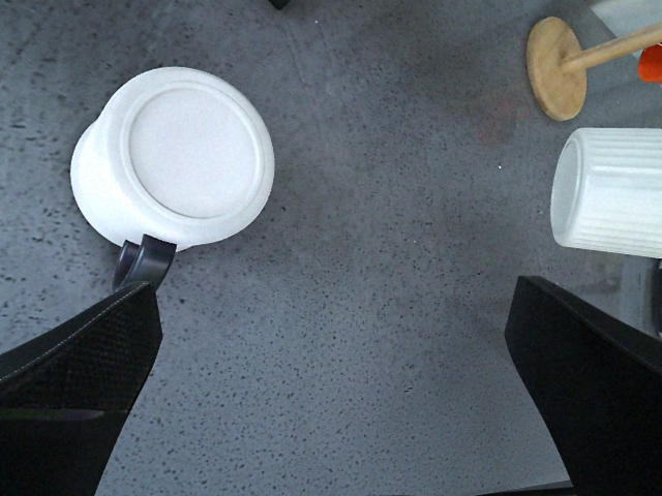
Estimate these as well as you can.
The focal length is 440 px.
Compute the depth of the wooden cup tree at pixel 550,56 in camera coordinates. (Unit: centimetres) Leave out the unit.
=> 55.0
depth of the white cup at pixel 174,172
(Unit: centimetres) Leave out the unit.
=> 20.7
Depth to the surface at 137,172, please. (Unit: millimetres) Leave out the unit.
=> 198
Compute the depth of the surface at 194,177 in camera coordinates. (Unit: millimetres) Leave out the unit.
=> 213
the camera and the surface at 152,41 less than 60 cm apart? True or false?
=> true
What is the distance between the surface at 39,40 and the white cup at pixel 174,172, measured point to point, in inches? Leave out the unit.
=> 5.0
